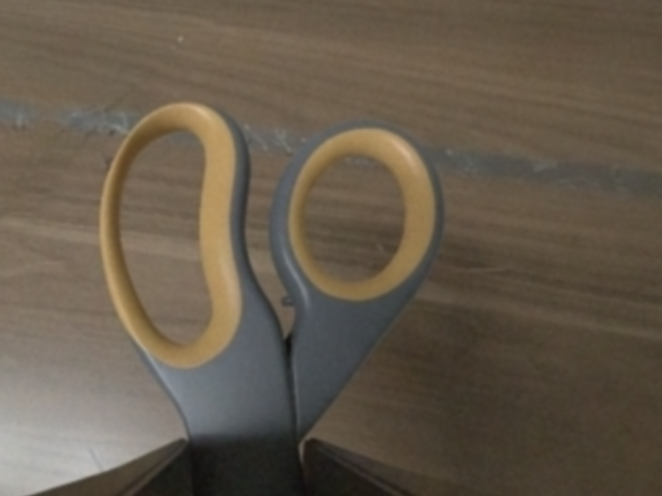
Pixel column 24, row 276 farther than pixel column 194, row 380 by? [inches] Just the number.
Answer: 4.4
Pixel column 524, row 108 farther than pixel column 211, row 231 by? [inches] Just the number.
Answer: 8.1
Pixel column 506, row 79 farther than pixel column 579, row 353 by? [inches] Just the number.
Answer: 2.4
